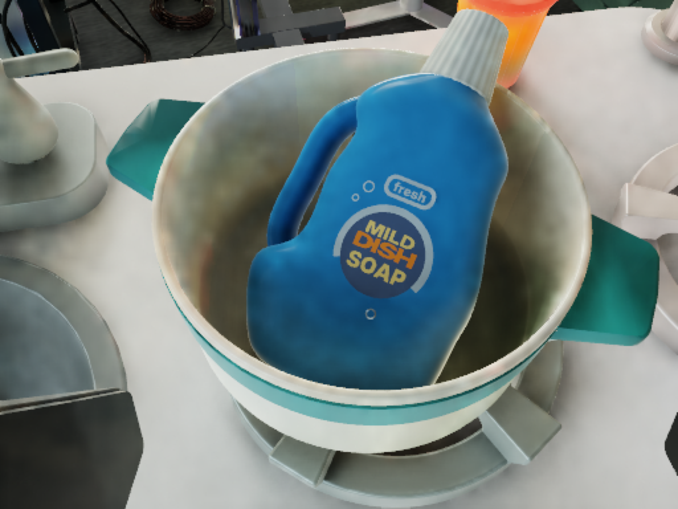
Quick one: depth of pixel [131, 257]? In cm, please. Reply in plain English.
26.9 cm.

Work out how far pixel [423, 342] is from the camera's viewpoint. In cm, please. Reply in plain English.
Roughly 17.7 cm.

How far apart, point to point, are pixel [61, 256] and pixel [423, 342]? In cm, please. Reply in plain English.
Around 17.1 cm.

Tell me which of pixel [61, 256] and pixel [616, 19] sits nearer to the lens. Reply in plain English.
Pretty sure it's pixel [61, 256].

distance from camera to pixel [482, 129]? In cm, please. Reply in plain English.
It's about 17.9 cm away.

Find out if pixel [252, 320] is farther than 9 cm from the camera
yes

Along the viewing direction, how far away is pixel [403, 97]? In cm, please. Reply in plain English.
I'd estimate 18.3 cm.

